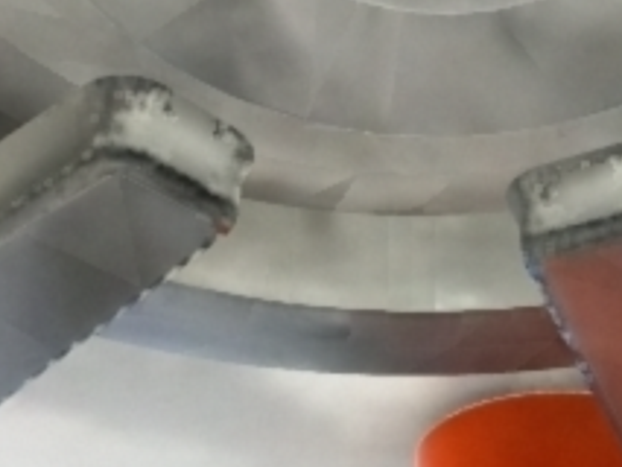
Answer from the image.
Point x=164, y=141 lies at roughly 0.086 m from the camera.
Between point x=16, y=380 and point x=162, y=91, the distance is 0.031 m.
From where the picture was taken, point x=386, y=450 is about 0.174 m away.
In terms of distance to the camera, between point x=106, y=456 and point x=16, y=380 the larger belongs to point x=106, y=456.
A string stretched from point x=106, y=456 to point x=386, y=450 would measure 0.038 m.
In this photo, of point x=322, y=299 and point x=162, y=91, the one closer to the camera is point x=162, y=91.
